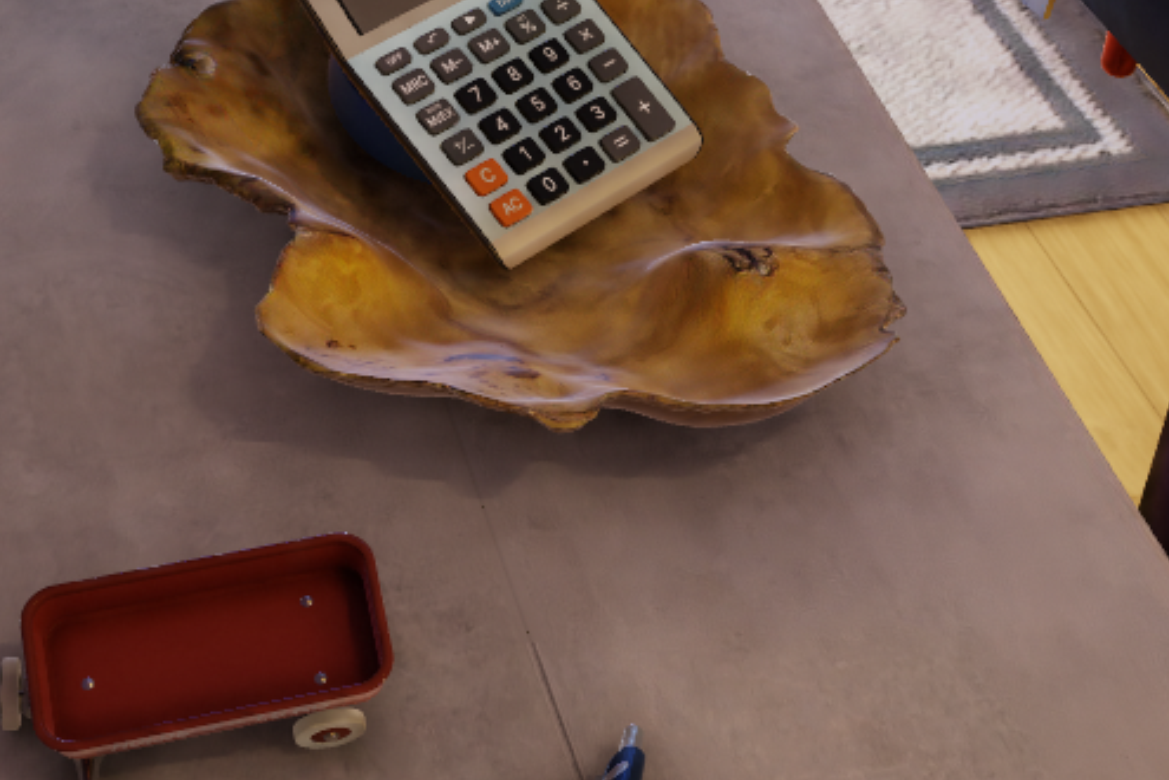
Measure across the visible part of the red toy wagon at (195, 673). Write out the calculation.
Actual size ≈ 11.3 cm
Edge pixels: (0, 713), (389, 635)
Apparent size = √((389 - 0)² + (713 - 635)²) = 397 px
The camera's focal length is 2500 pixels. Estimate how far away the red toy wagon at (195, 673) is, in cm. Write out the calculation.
Distance from the camera = focal length × actual size / apparent size = 2500 × 11.3 / 397 = 71.2 cm
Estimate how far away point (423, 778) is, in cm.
73.2
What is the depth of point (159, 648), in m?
0.72
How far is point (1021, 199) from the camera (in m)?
2.31
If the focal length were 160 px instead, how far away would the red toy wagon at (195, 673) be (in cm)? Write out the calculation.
Distance from the camera = focal length × actual size / apparent size = 160 × 11.3 / 397 = 4.6 cm
